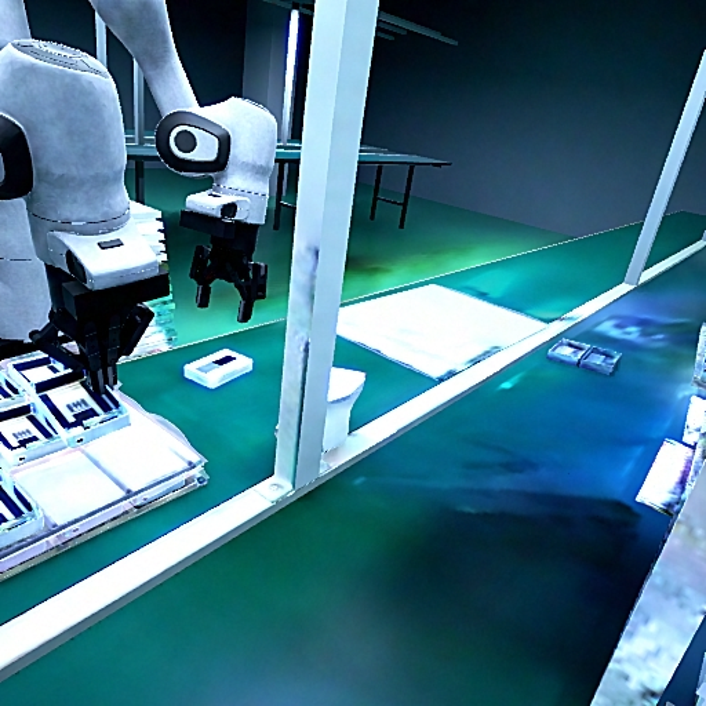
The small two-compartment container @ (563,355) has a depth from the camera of 51 inches.
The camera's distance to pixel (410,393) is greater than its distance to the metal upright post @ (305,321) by 15 inches.
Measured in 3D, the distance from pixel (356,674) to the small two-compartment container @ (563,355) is 38 inches.
